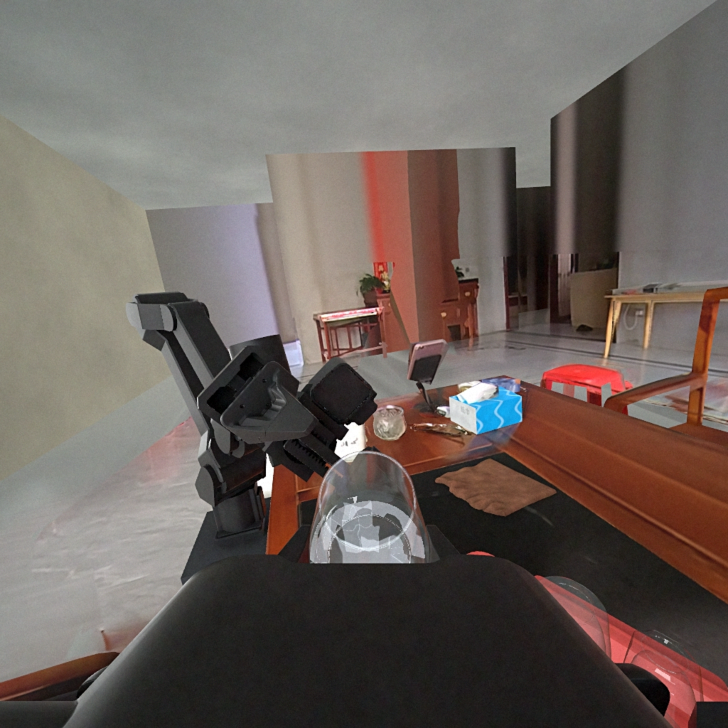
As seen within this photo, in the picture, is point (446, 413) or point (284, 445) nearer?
point (284, 445)

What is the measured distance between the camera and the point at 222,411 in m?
0.247

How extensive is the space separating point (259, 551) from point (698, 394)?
1588mm

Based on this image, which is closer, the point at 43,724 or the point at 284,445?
the point at 43,724

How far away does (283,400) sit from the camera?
221mm

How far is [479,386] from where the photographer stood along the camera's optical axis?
745 millimetres

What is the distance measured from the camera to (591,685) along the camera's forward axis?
0.071 ft

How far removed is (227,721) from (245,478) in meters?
0.478

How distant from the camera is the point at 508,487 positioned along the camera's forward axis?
0.510m

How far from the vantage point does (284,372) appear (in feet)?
0.807

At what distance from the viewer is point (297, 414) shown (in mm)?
199

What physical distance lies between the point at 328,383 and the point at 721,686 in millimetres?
346

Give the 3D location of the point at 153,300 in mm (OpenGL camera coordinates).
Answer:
(-308, 93, -467)

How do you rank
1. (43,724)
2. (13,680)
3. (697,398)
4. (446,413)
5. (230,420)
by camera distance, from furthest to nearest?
(697,398) → (446,413) → (13,680) → (230,420) → (43,724)

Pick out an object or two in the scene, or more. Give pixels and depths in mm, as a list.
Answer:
- brown cloth (500, 498): 484 mm
- glass container (386, 422): 709 mm
- phone stand (434, 353): 860 mm
- blue tissue box (497, 402): 709 mm
- wooden chair (707, 333): 1143 mm

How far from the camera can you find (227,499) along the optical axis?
1.492 feet

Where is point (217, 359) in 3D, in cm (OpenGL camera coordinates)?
(-19.1, 0.6, -41.5)
